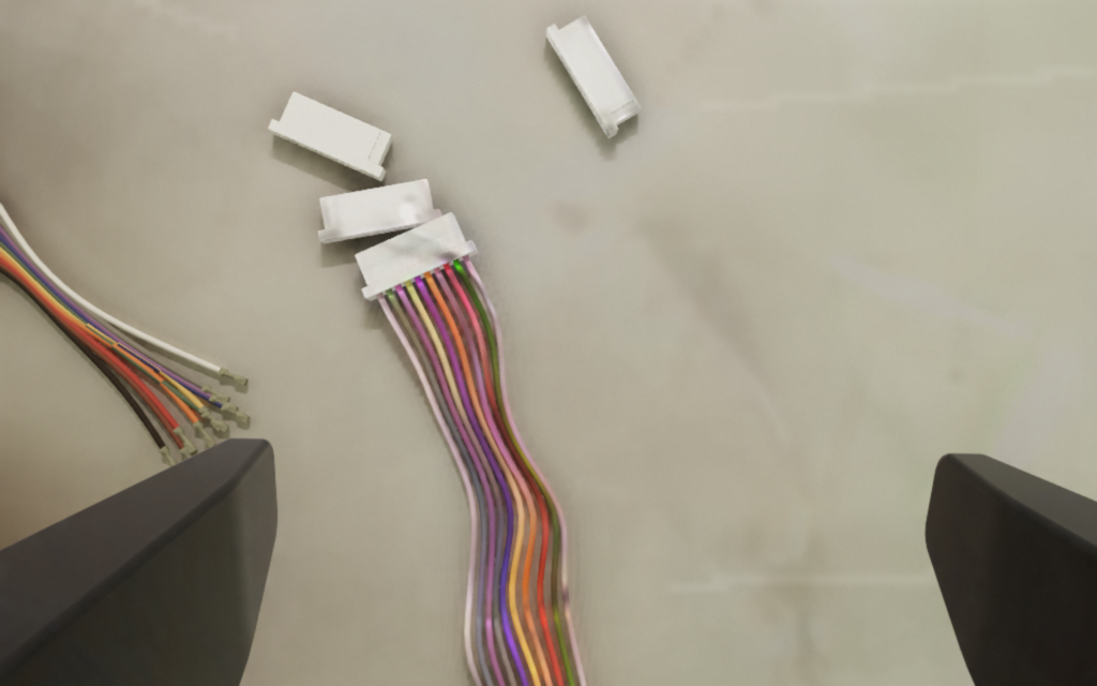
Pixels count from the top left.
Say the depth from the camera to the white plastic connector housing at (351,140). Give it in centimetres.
21.5 centimetres.
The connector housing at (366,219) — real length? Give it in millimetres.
21 millimetres.
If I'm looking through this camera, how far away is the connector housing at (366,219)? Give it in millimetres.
214 millimetres.
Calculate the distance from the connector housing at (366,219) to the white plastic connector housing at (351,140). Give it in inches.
0.6 inches.
